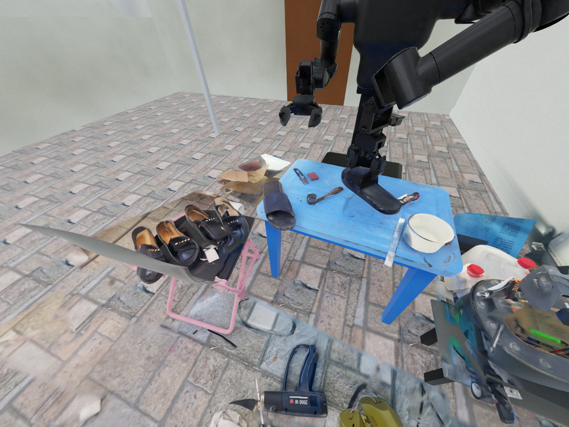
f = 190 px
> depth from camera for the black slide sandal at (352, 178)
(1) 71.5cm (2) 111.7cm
(1)
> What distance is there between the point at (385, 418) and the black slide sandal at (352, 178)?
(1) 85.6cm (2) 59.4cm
(1)
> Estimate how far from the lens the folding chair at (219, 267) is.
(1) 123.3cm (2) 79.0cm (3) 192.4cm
(2)
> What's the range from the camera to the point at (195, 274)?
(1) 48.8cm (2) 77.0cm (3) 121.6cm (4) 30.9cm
(2)
